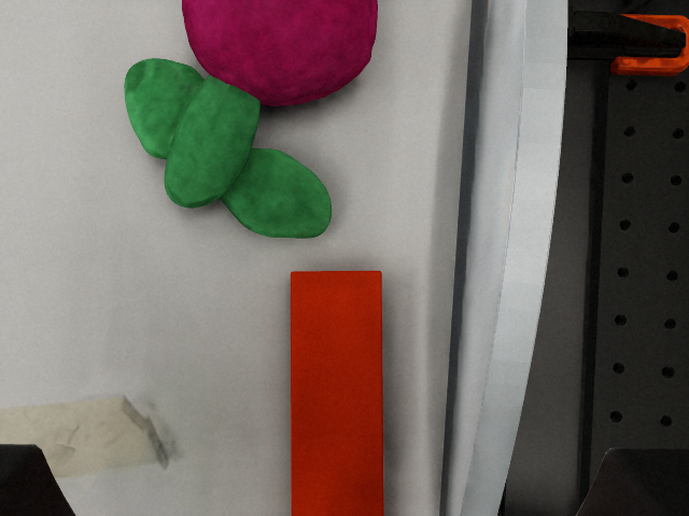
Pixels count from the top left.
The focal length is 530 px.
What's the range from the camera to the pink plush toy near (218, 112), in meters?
0.161

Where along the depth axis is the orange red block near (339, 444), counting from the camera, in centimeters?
16.5

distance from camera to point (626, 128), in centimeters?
28.7

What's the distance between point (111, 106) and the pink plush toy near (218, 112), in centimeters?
5.0

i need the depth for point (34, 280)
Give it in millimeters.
185

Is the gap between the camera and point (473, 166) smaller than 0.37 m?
Yes.

